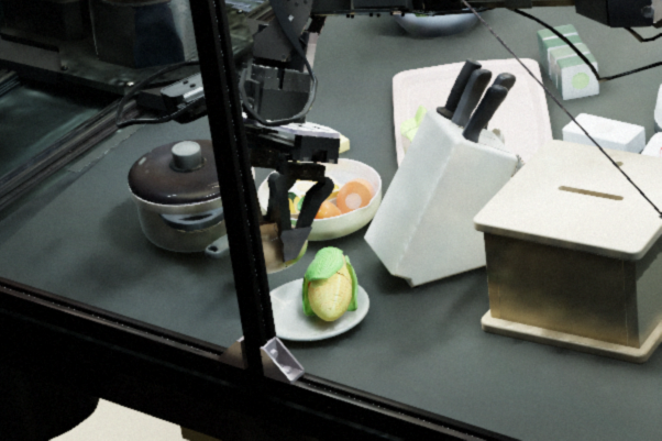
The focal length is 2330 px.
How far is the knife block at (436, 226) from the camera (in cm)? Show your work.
True size ≈ 14.0 cm
Edge pixels: (409, 283), (478, 143)
Size in pixels = √((478 − 409)² + (283 − 143)²) = 156 px
Depth = focal length × true size ÷ size in pixels = 2330 × 14.0 ÷ 156 = 209.1 cm
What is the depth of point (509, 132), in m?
2.276
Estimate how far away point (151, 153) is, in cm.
219.4
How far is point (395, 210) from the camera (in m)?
2.059
